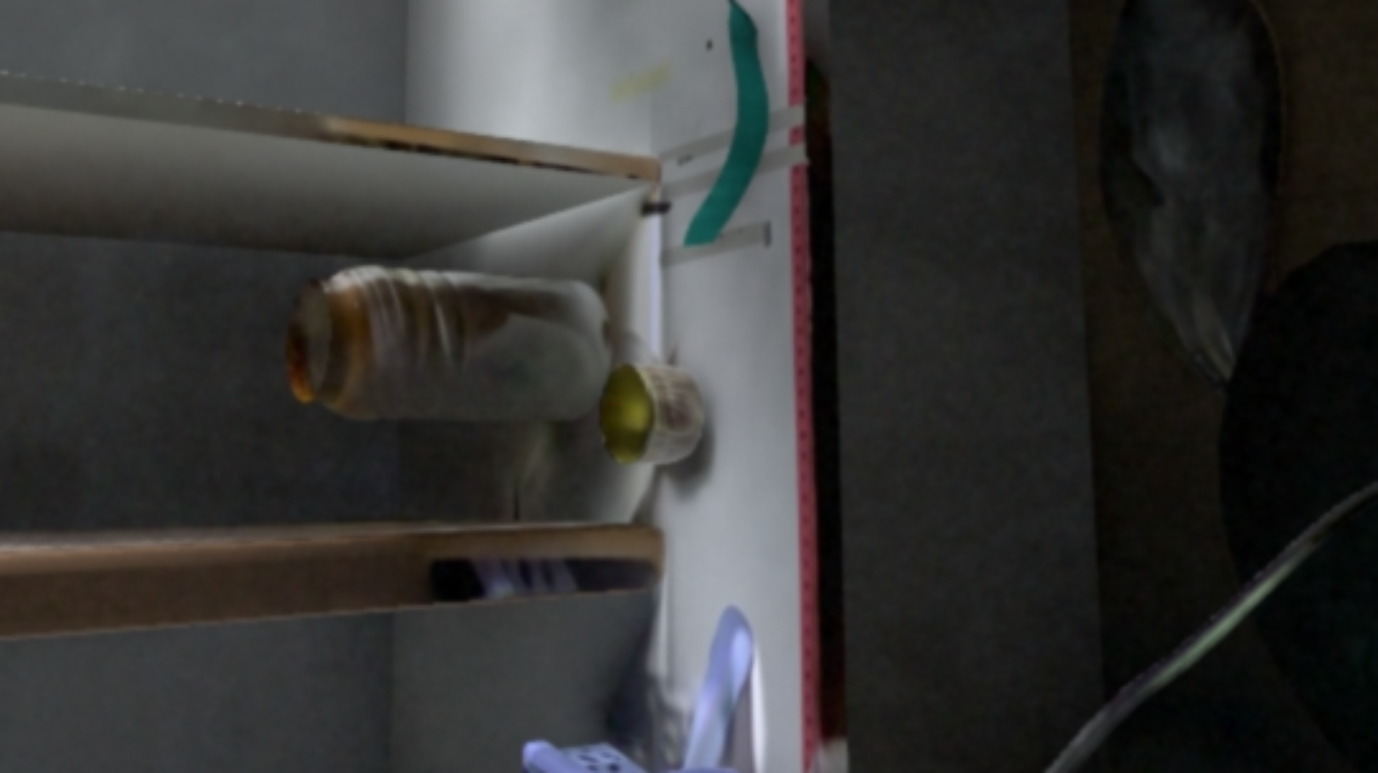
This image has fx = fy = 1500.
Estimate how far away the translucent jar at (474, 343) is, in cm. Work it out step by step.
True size ≈ 18.1 cm
Opposite edges: (286, 343), (612, 343)
Size in pixels = 612 − 286 = 326 px
Depth = focal length × true size / size in pixels = 1500 × 18.1 / 326 = 83.3 cm
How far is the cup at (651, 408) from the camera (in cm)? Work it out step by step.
True size ≈ 5.2 cm
Opposite edges: (651, 364), (651, 464)
Size in pixels = 464 − 364 = 100 px
Depth = focal length × true size / size in pixels = 1500 × 5.2 / 100 = 78.0 cm
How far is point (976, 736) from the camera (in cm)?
142.7
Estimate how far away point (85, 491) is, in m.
0.99
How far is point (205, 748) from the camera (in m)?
1.01
